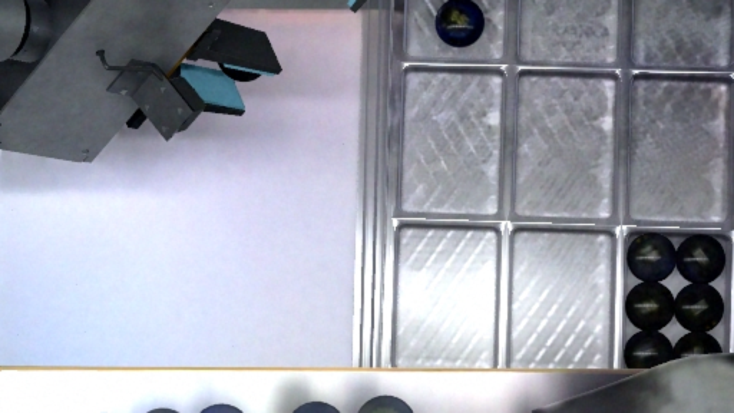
Prompt: How far into the scene is the point at x=220, y=42, counting from the camera? Tell me briefly.
Response: Somewhere near 1.69 m.

Prompt: Estimate how far from the lens the point at x=208, y=195 is. Tell me briefly.
Response: Looks like 1.87 m.

Prompt: Is the point at x=307, y=263 less than 3 m away from where the picture was taken?
Response: Yes

Prompt: Of the point at x=571, y=374 and the point at x=351, y=174, which one is farther from the camera? Answer in a sentence.
Response: I think the point at x=351, y=174.

Prompt: how far the point at x=351, y=174 from the point at x=220, y=42
Answer in a sentence.
Response: That's roughly 0.20 m.

Prompt: Next, the distance between the point at x=115, y=349 and the point at x=307, y=263. Tell me briefly.
Response: 0.13 m or so.

Prompt: How far does the point at x=566, y=399 lie from the point of view of this shot? Tell me briefly.
Response: 1.48 m from the camera.

Prompt: Could you estimate how far the point at x=115, y=349 is from the camera? Tell me briefly.
Response: Somewhere near 1.86 m.

